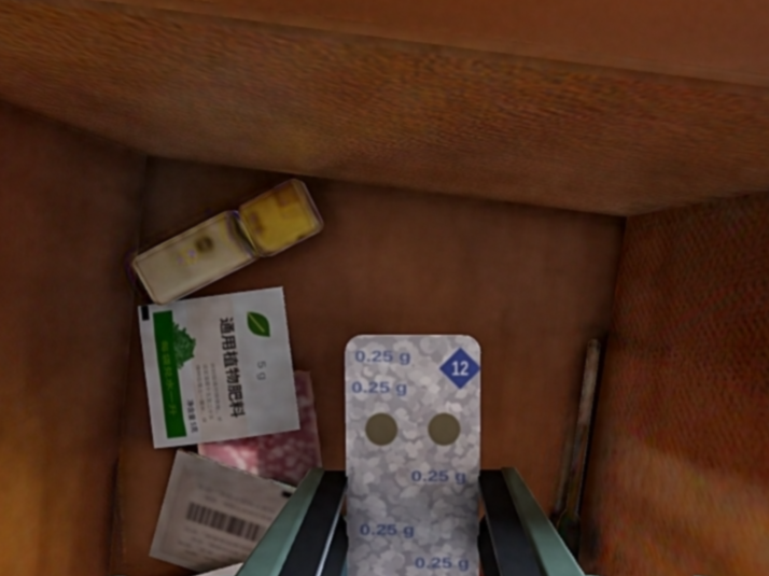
3 inches forward along the gripper axis — would that still leave it short of the small pink sachet at <288, 451>? True or false? false
Tell me the sideways offset of the small pink sachet at <288, 451> relative to the end effector. No need to be exact. Looks like 2 inches left.
